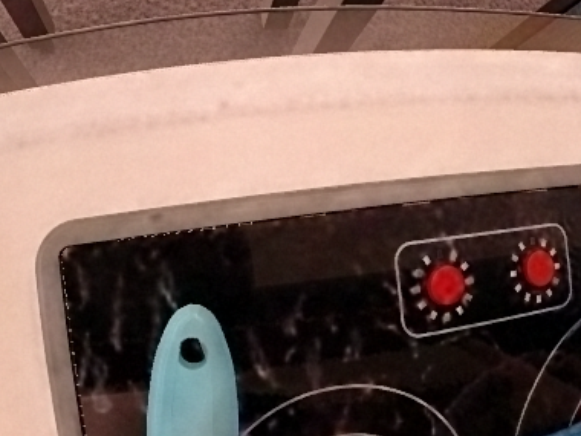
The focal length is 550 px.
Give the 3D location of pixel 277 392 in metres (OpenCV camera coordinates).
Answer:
(-0.003, 0.051, 0.155)

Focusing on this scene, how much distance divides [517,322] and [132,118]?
0.462 feet

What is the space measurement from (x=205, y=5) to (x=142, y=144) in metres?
0.757

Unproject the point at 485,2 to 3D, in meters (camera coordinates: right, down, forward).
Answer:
(0.377, -0.401, 0.944)

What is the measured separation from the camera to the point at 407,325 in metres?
0.165

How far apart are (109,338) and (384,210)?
0.091 m

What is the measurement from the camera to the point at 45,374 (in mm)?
147

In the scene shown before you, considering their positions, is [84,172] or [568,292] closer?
[84,172]

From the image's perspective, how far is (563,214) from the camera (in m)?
0.181

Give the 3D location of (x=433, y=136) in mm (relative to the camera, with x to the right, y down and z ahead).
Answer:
(48, -27, 179)

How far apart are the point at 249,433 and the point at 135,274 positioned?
58 millimetres

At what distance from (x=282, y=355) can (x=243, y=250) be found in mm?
33

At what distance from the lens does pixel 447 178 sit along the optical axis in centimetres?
17.2

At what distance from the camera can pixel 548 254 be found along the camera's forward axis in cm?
17.4

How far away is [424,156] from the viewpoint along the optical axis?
0.177m

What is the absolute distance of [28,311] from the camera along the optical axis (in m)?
0.148

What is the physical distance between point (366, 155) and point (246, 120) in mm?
39

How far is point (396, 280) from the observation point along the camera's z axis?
0.544 ft

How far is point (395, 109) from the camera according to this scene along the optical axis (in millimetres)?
177
